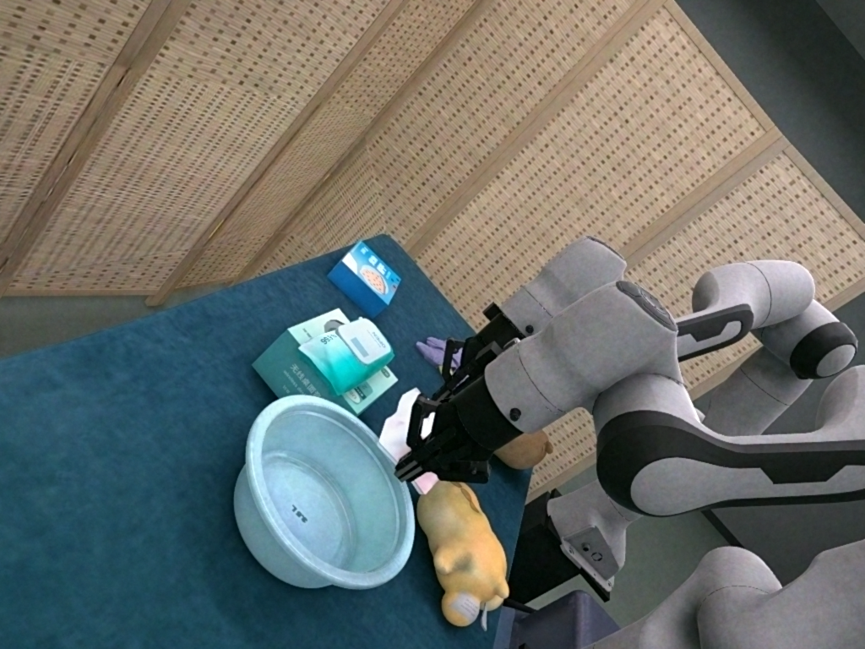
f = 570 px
Prompt: What's the teal wipes pack at (330, 360)'s width? Give it in cm. Tell me briefly.
Response: My estimate is 9.2 cm.

Prompt: When you look at this photo, can you tell me which of the two, the blue box at (363, 272) or the teal wipes pack at (330, 360), is positioned farther away from the camera that took it? Tell me briefly.
Response: It would be the blue box.

Prompt: Based on this photo, what's the distance between the yellow plush toy at (477, 587) and the blue box at (363, 272)? Give it in cm. Tell me briefly.
Response: Looks like 69.2 cm.

